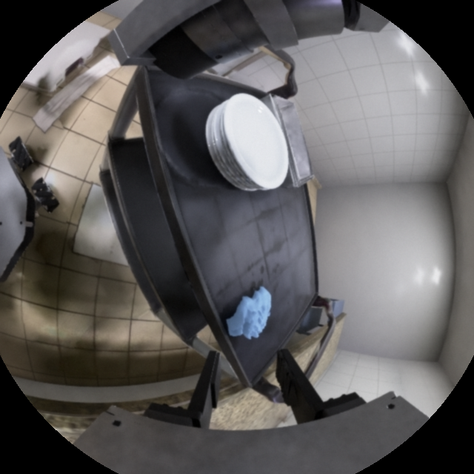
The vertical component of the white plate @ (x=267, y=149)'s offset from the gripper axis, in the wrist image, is 322 mm up.
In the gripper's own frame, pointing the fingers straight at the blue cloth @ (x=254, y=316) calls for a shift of 25 mm to the right and 25 mm down.
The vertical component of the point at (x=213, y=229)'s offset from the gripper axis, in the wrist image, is 149 mm up.
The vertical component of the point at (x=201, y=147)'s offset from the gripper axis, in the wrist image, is 293 mm up.
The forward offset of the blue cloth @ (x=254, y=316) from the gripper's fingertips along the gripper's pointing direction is 221 mm.
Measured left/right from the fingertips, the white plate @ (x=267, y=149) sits 55 mm to the right.
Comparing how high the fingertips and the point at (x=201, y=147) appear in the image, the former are lower.
